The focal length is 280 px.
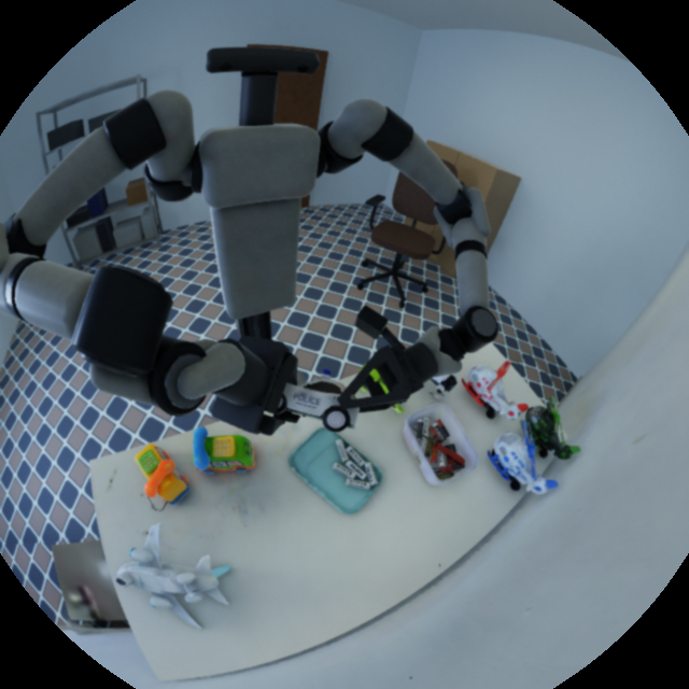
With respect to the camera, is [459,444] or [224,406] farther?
[459,444]

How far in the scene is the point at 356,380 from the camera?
325 millimetres

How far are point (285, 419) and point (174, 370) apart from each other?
0.647 feet

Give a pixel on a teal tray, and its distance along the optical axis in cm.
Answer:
(312, 461), 53.5 cm

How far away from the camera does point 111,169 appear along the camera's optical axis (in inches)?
8.01

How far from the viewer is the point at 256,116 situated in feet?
1.038

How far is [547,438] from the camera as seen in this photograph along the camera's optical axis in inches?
22.11

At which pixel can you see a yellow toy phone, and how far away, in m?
(169, 492), 0.389 m

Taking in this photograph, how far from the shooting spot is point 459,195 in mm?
453

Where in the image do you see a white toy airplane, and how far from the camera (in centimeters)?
(187, 579), 27.0 centimeters

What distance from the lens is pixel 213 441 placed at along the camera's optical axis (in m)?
0.458

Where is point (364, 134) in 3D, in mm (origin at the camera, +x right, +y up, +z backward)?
(31, 324, -341)

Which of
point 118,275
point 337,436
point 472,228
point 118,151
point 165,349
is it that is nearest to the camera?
point 118,275

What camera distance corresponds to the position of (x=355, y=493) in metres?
0.501

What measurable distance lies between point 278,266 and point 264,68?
1.270 ft

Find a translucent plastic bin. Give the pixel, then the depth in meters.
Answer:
(469, 462), 0.544 meters

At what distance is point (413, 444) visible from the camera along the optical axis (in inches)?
21.79

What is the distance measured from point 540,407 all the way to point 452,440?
11.16 inches

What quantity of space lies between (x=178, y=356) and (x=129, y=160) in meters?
0.278

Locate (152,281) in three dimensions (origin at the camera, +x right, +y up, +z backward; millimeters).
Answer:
(-123, 40, -145)

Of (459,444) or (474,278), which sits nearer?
(474,278)
